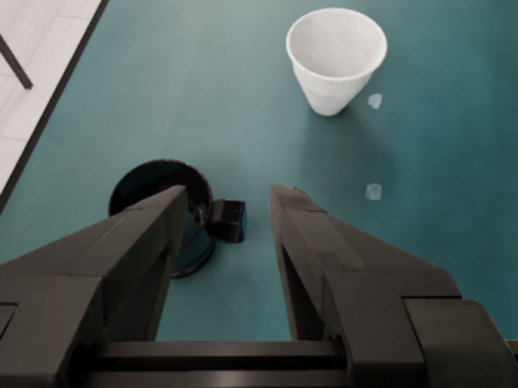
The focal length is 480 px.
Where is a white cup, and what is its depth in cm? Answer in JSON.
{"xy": [339, 48], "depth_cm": 43.5}
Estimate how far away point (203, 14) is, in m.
0.529
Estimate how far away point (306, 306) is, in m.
0.130
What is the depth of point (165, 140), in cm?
44.4
